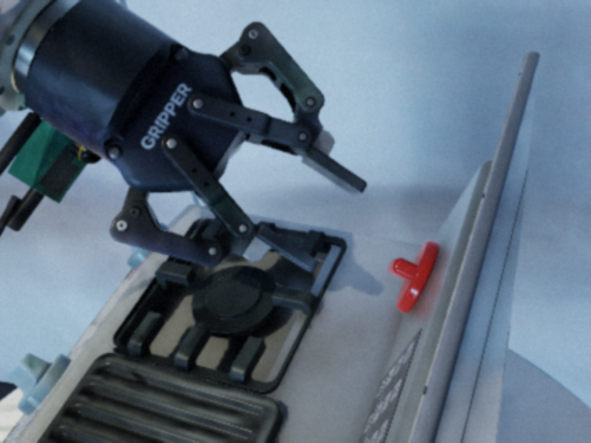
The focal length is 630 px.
- Tell me the distance from the viewpoint to point (162, 168).
[A] 21.4 centimeters
[B] 32.9 centimeters
- [B] 32.9 centimeters
- How far from the camera would you say point (482, 187) is?
[A] 31.6 centimeters
[B] 58.5 centimeters
[C] 17.1 centimeters
- [A] 31.6 centimeters
- What's the depth to point (355, 357)?
[A] 23.4 centimeters
[B] 34.9 centimeters
- [B] 34.9 centimeters
- Work out how far point (152, 400) is from the camera's viewpoint.
[A] 24.3 centimeters
[B] 34.5 centimeters
- [B] 34.5 centimeters
- Which is more close to camera, point (475, 244) or point (143, 396)?
[A] point (475, 244)
[B] point (143, 396)
- [A] point (475, 244)
- Please tell me the depth of point (361, 355) as seen from the camera.
[A] 21.9 centimeters
[B] 35.0 centimeters
- [B] 35.0 centimeters
